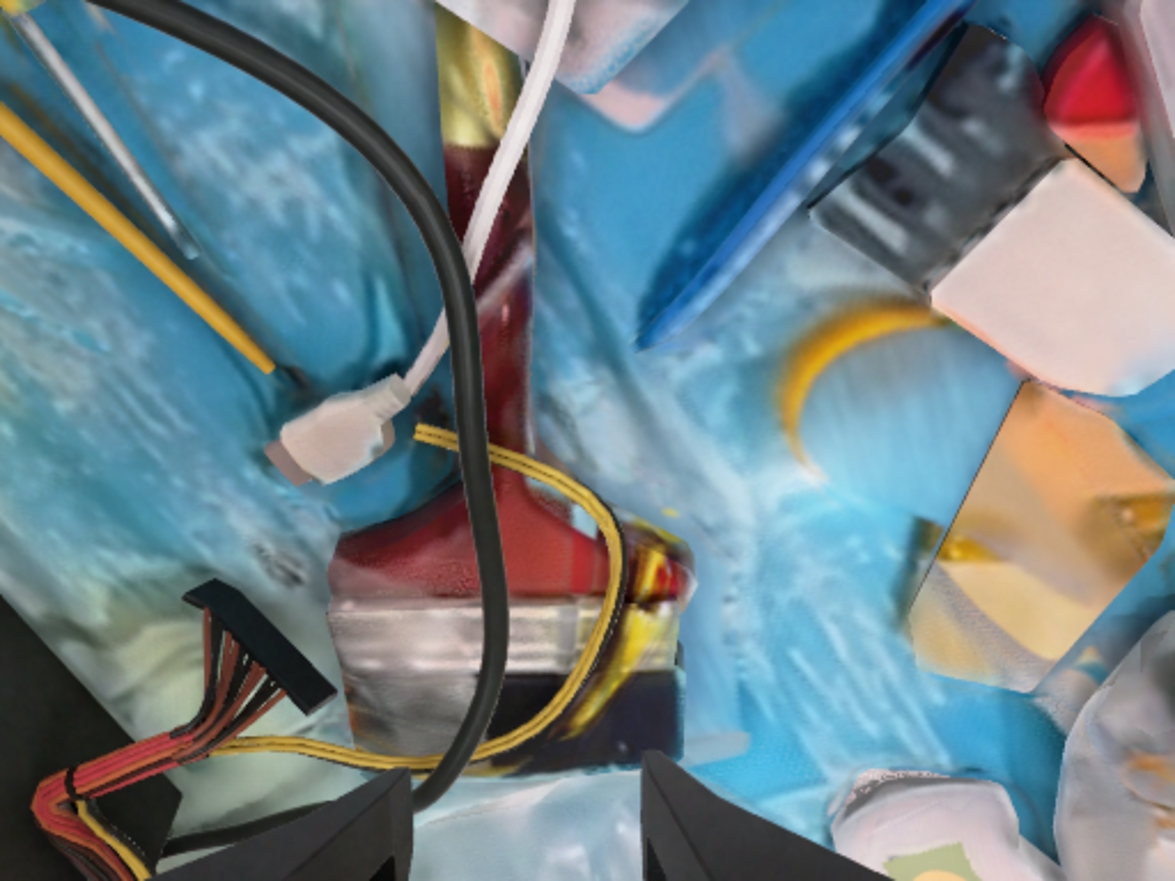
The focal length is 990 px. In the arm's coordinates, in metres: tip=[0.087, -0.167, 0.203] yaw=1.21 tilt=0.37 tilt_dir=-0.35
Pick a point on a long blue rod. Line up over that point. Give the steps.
Long blue rod: pixel (923, 26)
Where the gripper would land: (548, 384)
Gap right in the picture: about 0.078 m
Gap up in the picture: about 0.089 m
Picture right, in the arm's axes = (cos(yaw), sin(yaw)) = (cos(1.21), sin(1.21)) = (0.353, 0.936)
Picture up, in the arm's axes = (-sin(yaw), cos(yaw)) = (-0.936, 0.353)
Move = gap right * picture right + gap up * picture up = 0.078 * (0.353, 0.936) + 0.089 * (-0.936, 0.353) = (-0.056, 0.104) m
Goal = tip + move = (0.087, -0.167) + (-0.056, 0.104) = (0.031, -0.063) m
Distance to move = sqrt((-0.056)^2 + 0.104^2) = 0.118 m
Already lined up (within 0.02 m)? 0.118 >= 0.02, so no
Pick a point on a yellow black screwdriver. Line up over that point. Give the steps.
Yellow black screwdriver: pixel (17, 131)
Where the gripper would land: (548, 384)
Gap right in the picture: about -0.110 m
Gap up in the picture: about 0.070 m
Picture right, in the arm's axes = (cos(yaw), sin(yaw)) = (cos(1.21), sin(1.21)) = (0.353, 0.936)
Picture up, in the arm's axes = (-sin(yaw), cos(yaw)) = (-0.936, 0.353)
Move = gap right * picture right + gap up * picture up = -0.110 * (0.353, 0.936) + 0.070 * (-0.936, 0.353) = (-0.104, -0.078) m
Goal = tip + move = (0.087, -0.167) + (-0.104, -0.078) = (-0.017, -0.245) m
Distance to move = sqrt((-0.104)^2 + (-0.078)^2) = 0.130 m
Already lined up (within 0.02 m)? 0.130 >= 0.02, so no
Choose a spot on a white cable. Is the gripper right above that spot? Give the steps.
White cable: pixel (327, 446)
Where the gripper would land: (548, 384)
Gap right in the picture: about -0.057 m
Gap up in the picture: about -0.011 m
Picture right, in the arm's axes = (cos(yaw), sin(yaw)) = (cos(1.21), sin(1.21)) = (0.353, 0.936)
Picture up, in the arm's axes = (-sin(yaw), cos(yaw)) = (-0.936, 0.353)
Move = gap right * picture right + gap up * picture up = -0.057 * (0.353, 0.936) + (-0.011) * (-0.936, 0.353) = (-0.010, -0.057) m
Goal = tip + move = (0.087, -0.167) + (-0.010, -0.057) = (0.077, -0.224) m
Distance to move = sqrt((-0.010)^2 + (-0.057)^2) = 0.058 m
Lined up (within 0.02 m)? 0.058 >= 0.02, so no
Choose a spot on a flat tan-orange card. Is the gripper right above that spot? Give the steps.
Flat tan-orange card: pixel (994, 563)
Where the gripper would land: (548, 384)
Gap right in the picture: about 0.130 m
Gap up in the picture: about -0.062 m
Picture right, in the arm's axes = (cos(yaw), sin(yaw)) = (cos(1.21), sin(1.21)) = (0.353, 0.936)
Picture up, in the arm's axes = (-sin(yaw), cos(yaw)) = (-0.936, 0.353)
Move = gap right * picture right + gap up * picture up = 0.130 * (0.353, 0.936) + (-0.062) * (-0.936, 0.353) = (0.104, 0.100) m
Goal = tip + move = (0.087, -0.167) + (0.104, 0.100) = (0.191, -0.067) m
Distance to move = sqrt(0.104^2 + 0.100^2) = 0.144 m
Lined up (within 0.02 m)? 0.144 >= 0.02, so no
